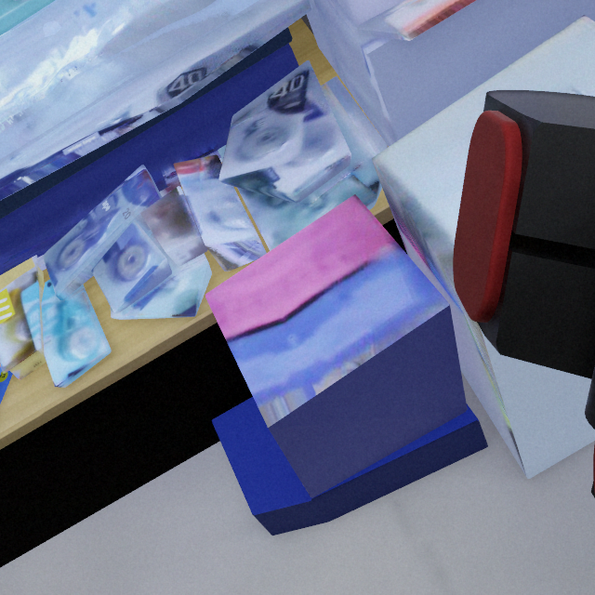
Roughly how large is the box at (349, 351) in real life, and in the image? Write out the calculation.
Physical span ≈ 26.1 cm
Edge pixels: (284, 241), (406, 445)
Span in the image = sqrt((406 - 284)^2 + (445 - 241)^2) = 238 px
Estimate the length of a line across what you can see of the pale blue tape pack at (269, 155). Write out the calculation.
Physical span ≈ 14.5 cm
Edge pixels: (230, 185), (331, 110)
Span in the image = sqrt((331 - 230)^2 + (185 - 110)^2) = 126 px
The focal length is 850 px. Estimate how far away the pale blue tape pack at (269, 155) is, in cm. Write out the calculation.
Depth = focal length * physical span / span in the image = 850 * 14.5 / 126 = 97.8 cm
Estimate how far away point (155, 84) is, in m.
0.996
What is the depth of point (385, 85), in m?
0.859
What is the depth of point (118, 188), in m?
1.062
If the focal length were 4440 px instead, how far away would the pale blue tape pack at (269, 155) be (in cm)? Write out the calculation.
Depth = focal length * physical span / span in the image = 4440 * 14.5 / 126 = 511.0 cm
